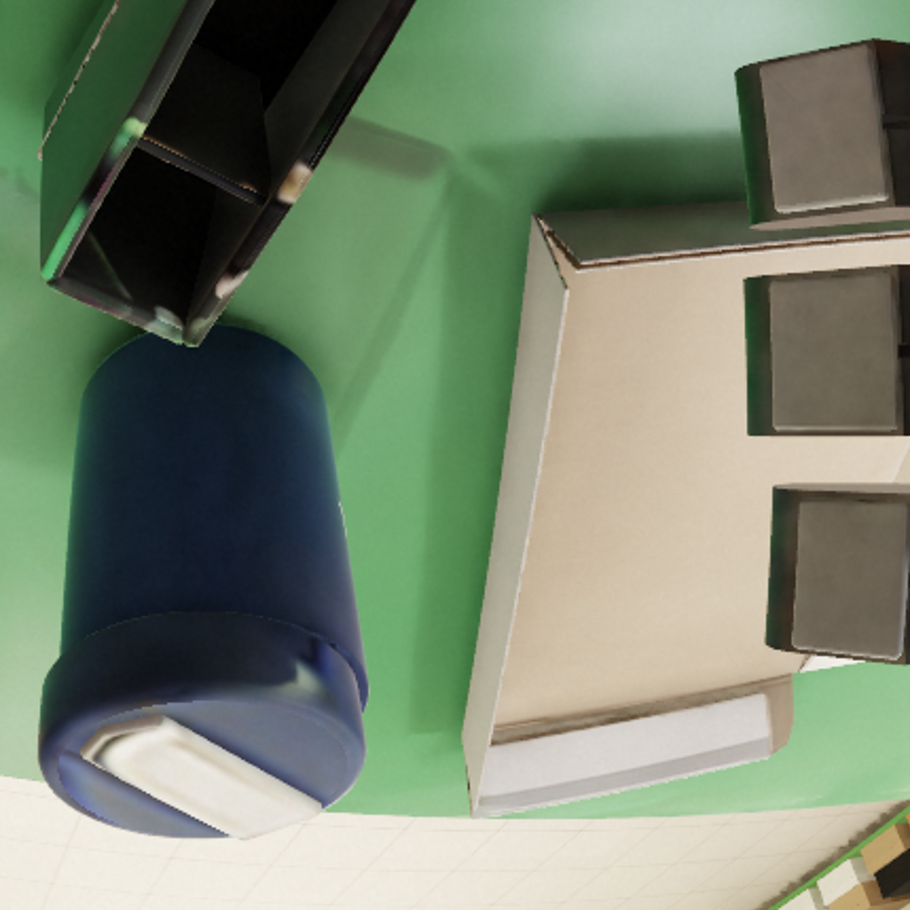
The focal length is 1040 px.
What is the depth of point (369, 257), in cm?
32.4
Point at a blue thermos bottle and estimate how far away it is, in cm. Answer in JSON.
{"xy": [257, 515], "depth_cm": 26.5}
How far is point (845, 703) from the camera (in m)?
0.559
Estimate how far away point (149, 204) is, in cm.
26.4
